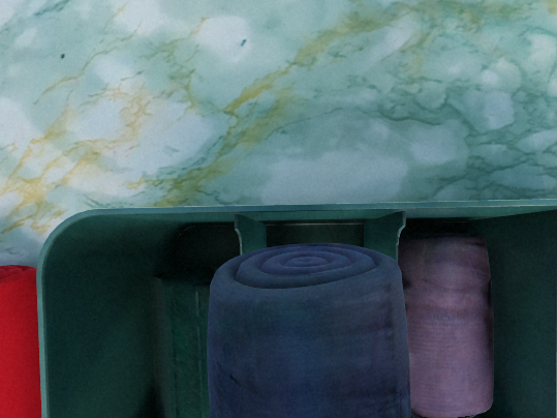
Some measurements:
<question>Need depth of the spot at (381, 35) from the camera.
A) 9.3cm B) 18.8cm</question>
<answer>B</answer>
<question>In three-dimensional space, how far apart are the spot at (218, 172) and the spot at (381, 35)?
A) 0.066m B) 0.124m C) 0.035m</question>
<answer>B</answer>
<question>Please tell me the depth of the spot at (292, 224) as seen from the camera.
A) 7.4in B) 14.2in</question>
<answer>A</answer>
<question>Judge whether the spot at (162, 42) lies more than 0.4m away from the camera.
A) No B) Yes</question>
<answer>A</answer>
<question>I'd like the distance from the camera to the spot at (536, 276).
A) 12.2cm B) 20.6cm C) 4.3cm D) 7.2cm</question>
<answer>A</answer>
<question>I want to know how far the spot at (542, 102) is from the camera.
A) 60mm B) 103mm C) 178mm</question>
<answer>C</answer>
